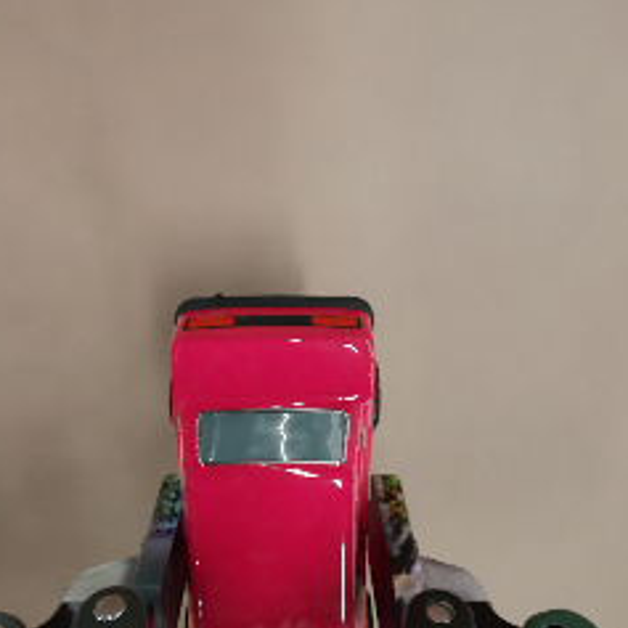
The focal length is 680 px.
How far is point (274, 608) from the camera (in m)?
0.138
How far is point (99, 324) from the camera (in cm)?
22.2
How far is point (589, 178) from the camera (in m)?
0.209
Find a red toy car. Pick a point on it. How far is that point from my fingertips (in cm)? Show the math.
Where the fingertips would meet: at (277, 499), depth: about 16.6 cm
Red toy car: at (287, 425), depth: about 13.8 cm
Forward = object depth - fingertip depth = 13.8 - 16.6 = -2.8 cm
Right of the fingertips: about 0.3 cm
Down from the fingertips: about -2.6 cm
Distance = sqrt(forward^2 + right^2 + down^2) = sqrt((-2.8)^2 + 0.3^2 + (-2.6)^2) = 3.8 cm
